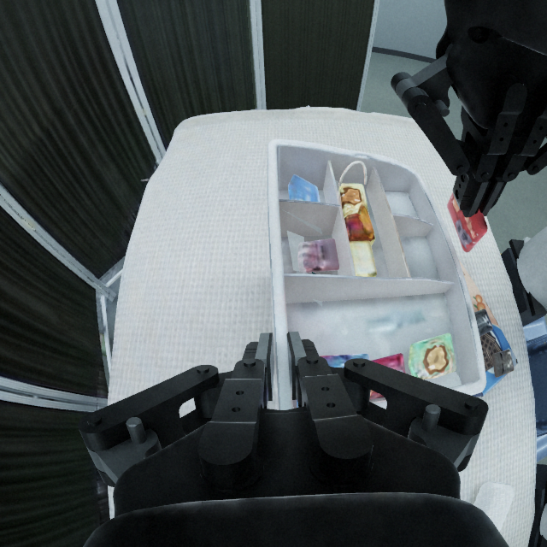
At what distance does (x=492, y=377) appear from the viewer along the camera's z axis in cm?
30.4

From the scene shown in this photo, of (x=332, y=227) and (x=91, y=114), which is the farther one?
(x=91, y=114)

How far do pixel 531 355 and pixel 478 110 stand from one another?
697 millimetres

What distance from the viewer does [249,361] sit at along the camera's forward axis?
11.0 cm

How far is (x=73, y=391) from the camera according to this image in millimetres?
729

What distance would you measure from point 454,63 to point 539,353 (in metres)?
0.704

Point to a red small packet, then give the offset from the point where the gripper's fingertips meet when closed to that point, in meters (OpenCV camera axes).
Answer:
[474,224], offset (0.129, -0.075, 0.003)

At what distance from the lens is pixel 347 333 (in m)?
0.202

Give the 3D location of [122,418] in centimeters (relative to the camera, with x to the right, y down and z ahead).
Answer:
(-4.6, 4.4, 7.0)

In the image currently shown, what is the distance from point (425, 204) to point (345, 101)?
139.7 cm

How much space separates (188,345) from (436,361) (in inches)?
12.76

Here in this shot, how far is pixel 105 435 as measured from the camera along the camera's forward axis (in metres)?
0.063

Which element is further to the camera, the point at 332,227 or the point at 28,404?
the point at 28,404

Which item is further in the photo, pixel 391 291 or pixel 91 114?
pixel 91 114

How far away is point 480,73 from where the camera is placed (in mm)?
72

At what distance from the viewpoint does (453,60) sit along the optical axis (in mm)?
73

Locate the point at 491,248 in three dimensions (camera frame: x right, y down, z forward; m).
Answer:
(0.439, -0.051, 0.452)

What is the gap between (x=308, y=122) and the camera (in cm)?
62.3
